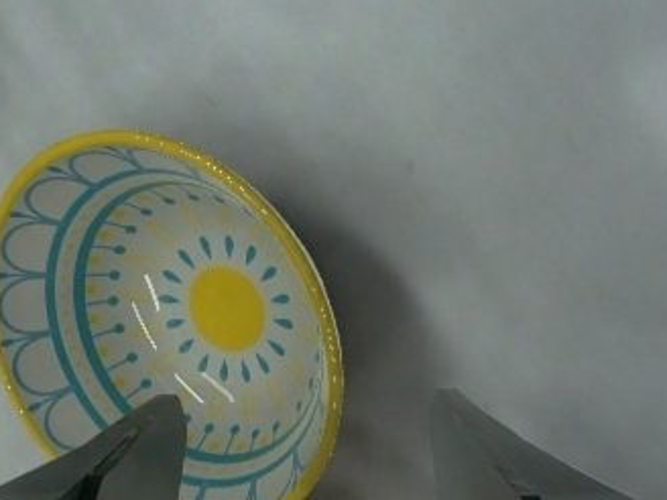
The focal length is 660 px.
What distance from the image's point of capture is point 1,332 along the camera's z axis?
0.688 ft

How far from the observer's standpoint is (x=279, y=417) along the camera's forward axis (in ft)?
0.704

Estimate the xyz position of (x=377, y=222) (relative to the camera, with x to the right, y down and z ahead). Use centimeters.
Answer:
(1.3, -0.7, 21.1)

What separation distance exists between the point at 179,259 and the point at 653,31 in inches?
6.01

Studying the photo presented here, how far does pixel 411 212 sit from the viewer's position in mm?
206

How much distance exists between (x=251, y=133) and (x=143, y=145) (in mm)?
56

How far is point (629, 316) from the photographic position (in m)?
0.187

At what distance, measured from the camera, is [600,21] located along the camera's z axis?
0.587 feet

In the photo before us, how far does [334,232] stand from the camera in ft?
0.713

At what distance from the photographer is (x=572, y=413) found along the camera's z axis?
0.198 metres

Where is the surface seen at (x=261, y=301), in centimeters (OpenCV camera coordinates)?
(-2.4, 1.9, 22.0)

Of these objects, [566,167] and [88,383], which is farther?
[88,383]

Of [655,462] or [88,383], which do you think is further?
[88,383]

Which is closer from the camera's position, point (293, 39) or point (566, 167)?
point (566, 167)

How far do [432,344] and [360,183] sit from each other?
0.056 m

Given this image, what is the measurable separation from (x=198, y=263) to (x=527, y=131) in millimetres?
112

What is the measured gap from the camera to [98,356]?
0.229m
